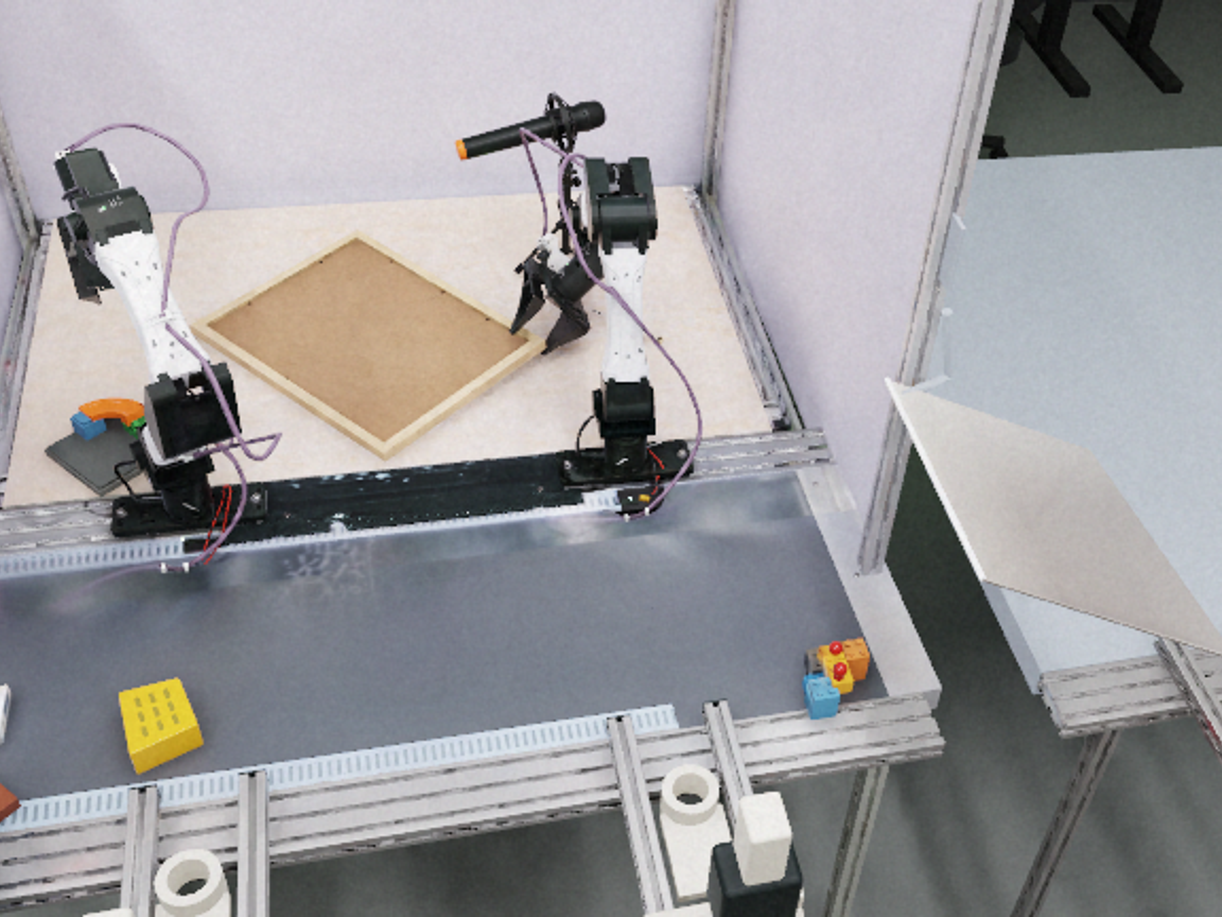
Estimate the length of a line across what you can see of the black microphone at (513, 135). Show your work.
Actual size ≈ 15.7 cm
Endpoints: (456, 151), (551, 125)
Apparent size = √((551 − 456)² + (151 − 125)²) = 98 px
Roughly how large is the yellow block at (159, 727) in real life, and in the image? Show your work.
Actual size ≈ 9.6 cm
Endpoints: (145, 686), (170, 759)
Apparent size = √((170 − 145)² + (759 − 686)²) = 77 px
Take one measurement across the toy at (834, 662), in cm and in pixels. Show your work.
Actual size ≈ 8.0 cm
Endpoints: (832, 641), (839, 702)
Apparent size = √((839 − 832)² + (702 − 641)²) = 61 px
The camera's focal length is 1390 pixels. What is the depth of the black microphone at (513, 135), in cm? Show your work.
Distance from the camera = focal length × actual size ÷ apparent size = 1390 × 15.7 ÷ 98 = 222.7 cm
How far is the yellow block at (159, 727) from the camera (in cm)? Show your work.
Distance from the camera = focal length × actual size ÷ apparent size = 1390 × 9.6 ÷ 77 = 173.3 cm
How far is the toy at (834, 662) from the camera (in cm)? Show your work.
Distance from the camera = focal length × actual size ÷ apparent size = 1390 × 8.0 ÷ 61 = 182.3 cm
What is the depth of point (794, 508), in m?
2.071
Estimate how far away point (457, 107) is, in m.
2.492
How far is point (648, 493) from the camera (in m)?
2.072
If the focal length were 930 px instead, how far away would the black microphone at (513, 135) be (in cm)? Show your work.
Distance from the camera = focal length × actual size ÷ apparent size = 930 × 15.7 ÷ 98 = 149.0 cm
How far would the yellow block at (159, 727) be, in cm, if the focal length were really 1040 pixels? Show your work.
Distance from the camera = focal length × actual size ÷ apparent size = 1040 × 9.6 ÷ 77 = 129.7 cm
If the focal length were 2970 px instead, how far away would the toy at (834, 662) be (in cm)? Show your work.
Distance from the camera = focal length × actual size ÷ apparent size = 2970 × 8.0 ÷ 61 = 389.5 cm
